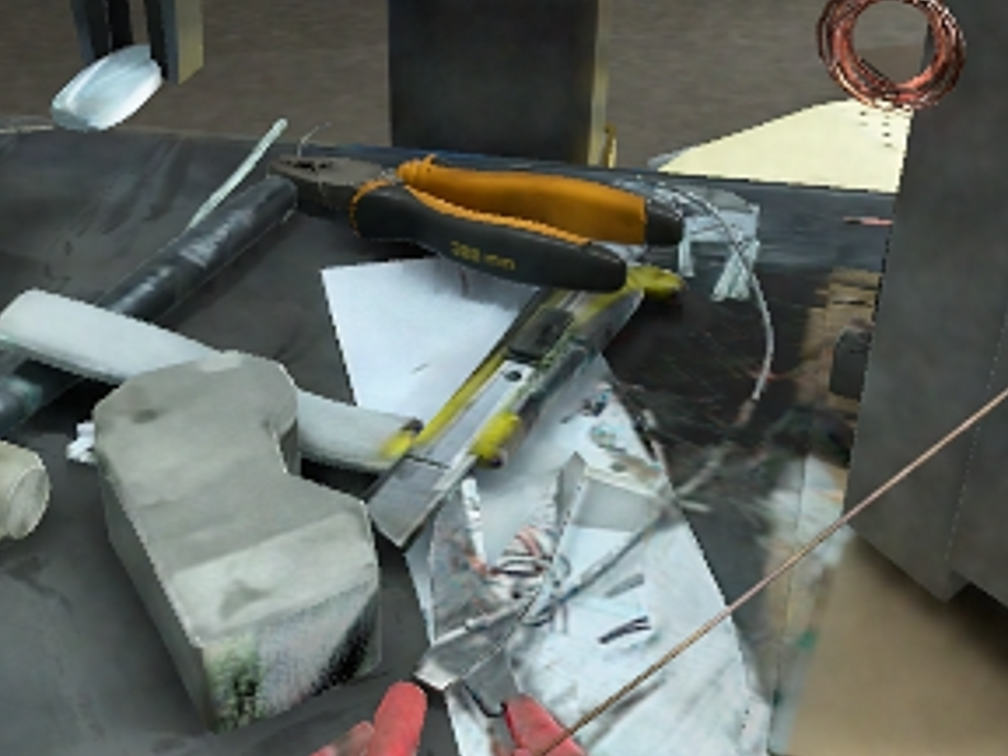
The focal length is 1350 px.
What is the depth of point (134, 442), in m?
0.395
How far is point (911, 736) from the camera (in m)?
0.343
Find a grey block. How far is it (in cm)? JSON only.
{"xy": [183, 505], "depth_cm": 37.0}
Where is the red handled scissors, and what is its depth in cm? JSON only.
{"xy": [404, 705], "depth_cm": 34.0}
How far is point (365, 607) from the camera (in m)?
0.350
